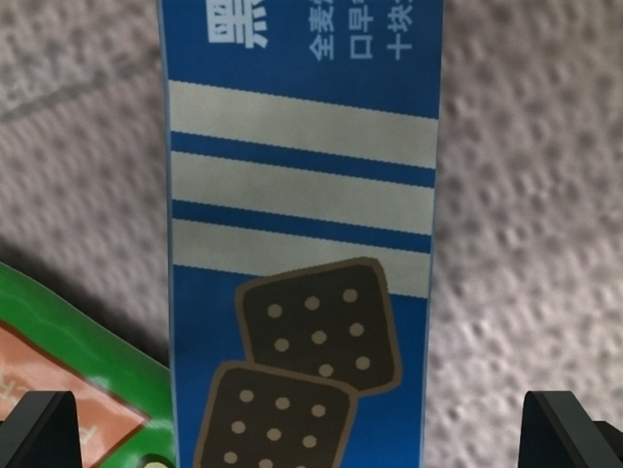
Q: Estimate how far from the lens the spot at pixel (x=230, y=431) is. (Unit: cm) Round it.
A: 15 centimeters.
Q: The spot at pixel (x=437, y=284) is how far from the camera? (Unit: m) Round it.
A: 0.19 meters.
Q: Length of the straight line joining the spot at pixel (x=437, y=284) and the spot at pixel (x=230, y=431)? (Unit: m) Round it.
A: 0.07 meters.
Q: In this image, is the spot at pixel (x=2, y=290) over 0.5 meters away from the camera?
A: No.
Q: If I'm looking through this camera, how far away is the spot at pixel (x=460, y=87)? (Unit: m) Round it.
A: 0.17 meters.
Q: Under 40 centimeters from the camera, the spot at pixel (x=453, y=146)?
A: Yes.
